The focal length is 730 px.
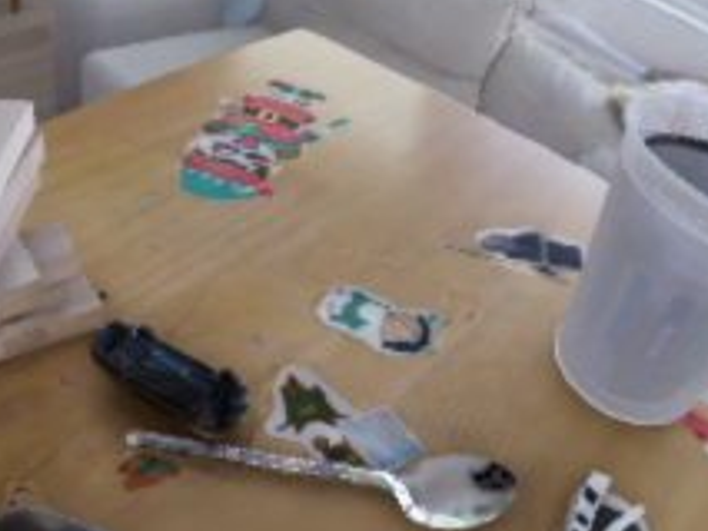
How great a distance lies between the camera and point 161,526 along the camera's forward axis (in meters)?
0.269

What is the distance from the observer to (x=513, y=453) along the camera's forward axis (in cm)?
32.5

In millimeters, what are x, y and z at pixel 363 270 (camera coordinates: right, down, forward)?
(6, 3, 405)

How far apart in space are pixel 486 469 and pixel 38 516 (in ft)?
0.592

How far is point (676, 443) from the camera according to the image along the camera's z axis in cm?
34.3

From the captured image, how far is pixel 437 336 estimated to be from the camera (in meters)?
0.375

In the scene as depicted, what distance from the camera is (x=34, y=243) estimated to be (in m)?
0.312

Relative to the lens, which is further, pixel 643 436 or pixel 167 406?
pixel 643 436

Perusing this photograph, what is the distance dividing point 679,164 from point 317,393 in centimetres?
21.2

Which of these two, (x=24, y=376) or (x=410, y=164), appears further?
(x=410, y=164)

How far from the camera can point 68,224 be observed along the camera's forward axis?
392mm

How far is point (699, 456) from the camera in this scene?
338mm

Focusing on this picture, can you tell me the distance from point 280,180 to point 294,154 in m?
0.033

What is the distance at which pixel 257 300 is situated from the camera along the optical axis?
0.373 metres

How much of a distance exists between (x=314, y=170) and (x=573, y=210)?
7.11 inches

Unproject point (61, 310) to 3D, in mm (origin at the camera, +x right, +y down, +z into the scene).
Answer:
(-137, 20, 324)

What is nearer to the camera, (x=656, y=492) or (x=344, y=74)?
(x=656, y=492)
